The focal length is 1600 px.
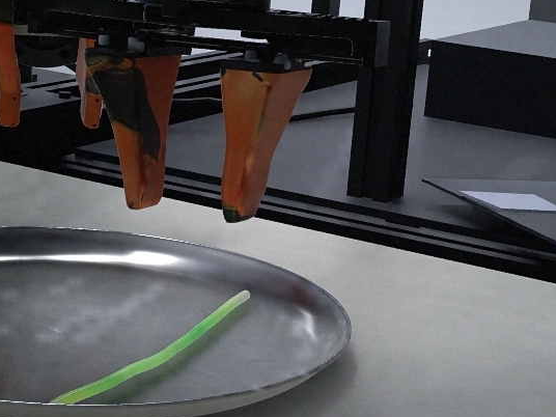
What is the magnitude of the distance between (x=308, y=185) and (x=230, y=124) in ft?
1.48

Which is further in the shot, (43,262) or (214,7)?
(43,262)

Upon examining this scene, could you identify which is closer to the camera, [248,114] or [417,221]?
[248,114]

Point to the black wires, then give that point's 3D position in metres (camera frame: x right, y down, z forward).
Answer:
(297,117), at (0.016, -0.077, 1.359)

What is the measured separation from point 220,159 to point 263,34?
509 millimetres

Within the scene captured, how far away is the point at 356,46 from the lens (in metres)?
0.67

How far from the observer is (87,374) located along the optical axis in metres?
0.68

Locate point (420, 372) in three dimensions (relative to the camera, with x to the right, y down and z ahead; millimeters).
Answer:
(65, 75, 726)

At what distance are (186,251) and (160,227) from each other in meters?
0.10

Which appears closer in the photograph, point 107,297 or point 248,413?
point 248,413

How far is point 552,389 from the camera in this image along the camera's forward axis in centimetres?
71.9

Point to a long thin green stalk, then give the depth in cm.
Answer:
[203, 327], 74.1 cm

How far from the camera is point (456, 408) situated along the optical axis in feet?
2.25

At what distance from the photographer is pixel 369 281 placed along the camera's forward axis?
2.837 ft

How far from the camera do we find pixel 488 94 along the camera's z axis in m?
1.41

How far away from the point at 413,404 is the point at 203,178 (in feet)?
1.56

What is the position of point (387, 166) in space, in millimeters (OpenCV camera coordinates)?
(75, -29, 1091)

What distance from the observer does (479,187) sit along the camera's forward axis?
3.591ft

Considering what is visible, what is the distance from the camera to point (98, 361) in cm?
70.1
